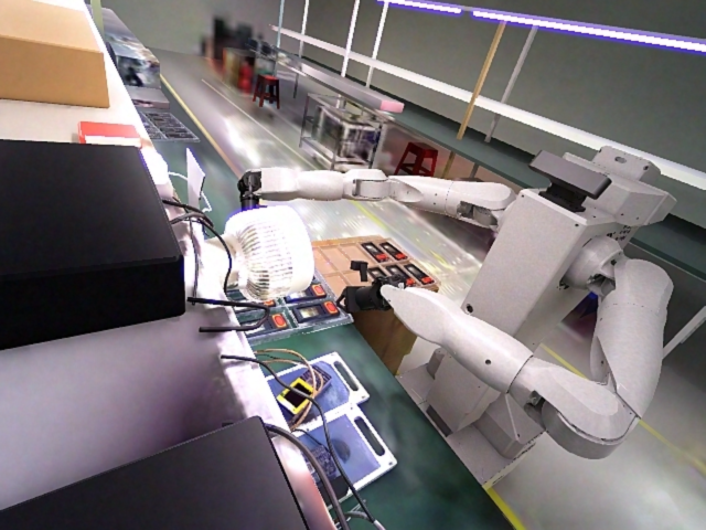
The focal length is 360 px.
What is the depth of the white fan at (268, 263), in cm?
57.0
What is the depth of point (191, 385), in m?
0.278
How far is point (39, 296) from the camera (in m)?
0.258
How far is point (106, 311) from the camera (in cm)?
29.3
